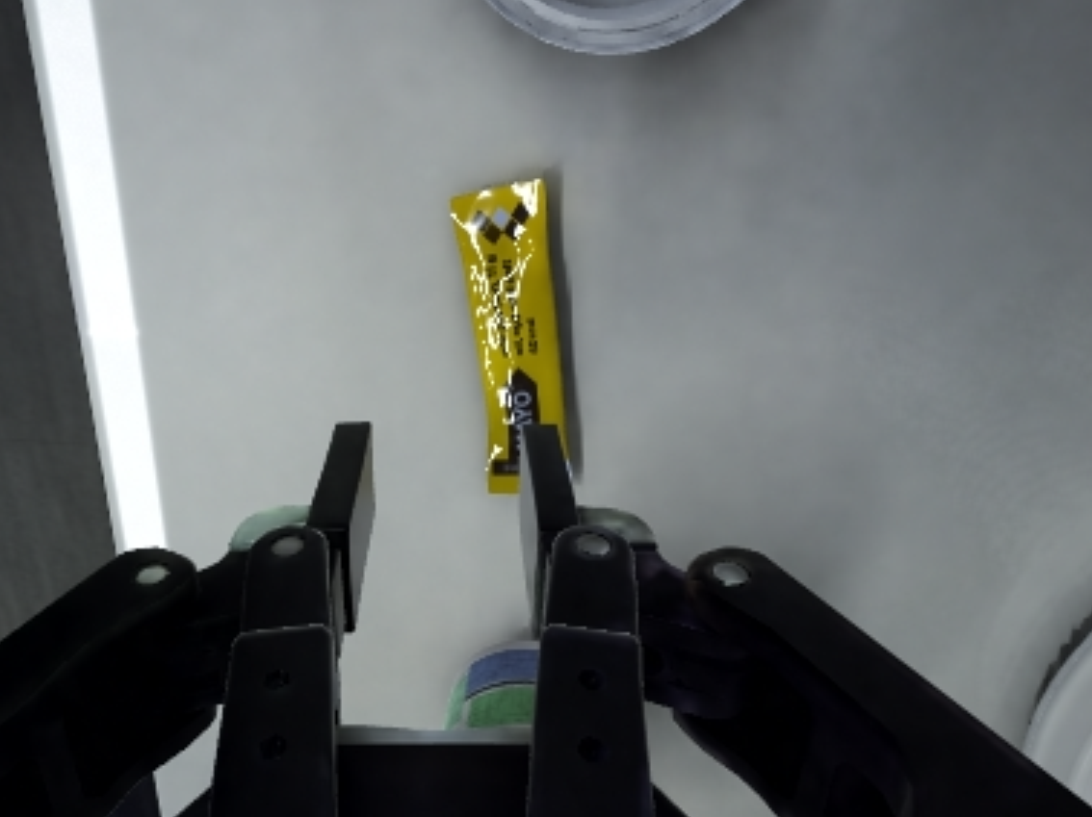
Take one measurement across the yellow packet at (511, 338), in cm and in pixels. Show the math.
Real span: about 2.6 cm
Endpoints: (476, 343), (556, 332)
Span in pixels = sqrt((556 - 476)^2 + (343 - 332)^2) = 81 px
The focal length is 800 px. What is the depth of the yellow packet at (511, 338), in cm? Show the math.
Depth = focal length * real span / span in pixels = 800 * 2.6 / 81 = 25.7 cm
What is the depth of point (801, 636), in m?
0.100
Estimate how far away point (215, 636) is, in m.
0.112
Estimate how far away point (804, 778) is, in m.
0.100
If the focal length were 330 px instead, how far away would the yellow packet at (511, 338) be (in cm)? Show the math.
Depth = focal length * real span / span in pixels = 330 * 2.6 / 81 = 10.6 cm
